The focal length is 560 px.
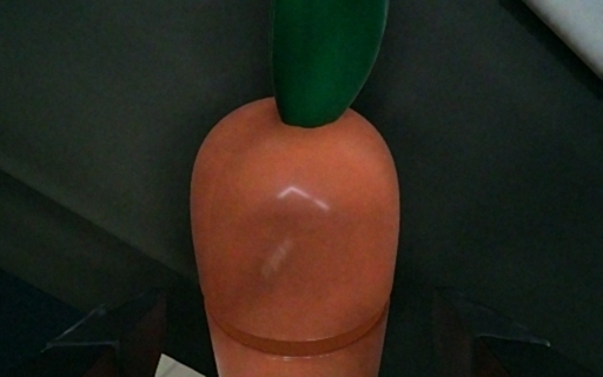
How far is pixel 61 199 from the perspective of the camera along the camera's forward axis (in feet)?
0.426

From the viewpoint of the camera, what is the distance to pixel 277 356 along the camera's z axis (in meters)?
0.102

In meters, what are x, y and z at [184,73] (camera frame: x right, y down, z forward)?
(-0.024, -0.023, 0.115)

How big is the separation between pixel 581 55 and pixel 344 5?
0.190 feet

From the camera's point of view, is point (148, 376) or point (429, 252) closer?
point (148, 376)

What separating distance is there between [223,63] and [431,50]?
0.138 feet

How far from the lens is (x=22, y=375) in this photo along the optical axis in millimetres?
87

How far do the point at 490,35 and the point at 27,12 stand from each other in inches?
3.56

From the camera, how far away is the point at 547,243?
0.137m

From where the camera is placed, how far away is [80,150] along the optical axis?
124 millimetres

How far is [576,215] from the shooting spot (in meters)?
0.133

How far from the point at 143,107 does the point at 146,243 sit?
35 mm

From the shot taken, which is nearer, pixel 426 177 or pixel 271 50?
pixel 271 50

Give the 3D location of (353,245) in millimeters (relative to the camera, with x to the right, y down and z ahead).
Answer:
(9, 9, 92)

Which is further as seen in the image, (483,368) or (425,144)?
(425,144)

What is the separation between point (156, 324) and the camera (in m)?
0.121

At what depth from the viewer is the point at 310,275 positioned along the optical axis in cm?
9.1
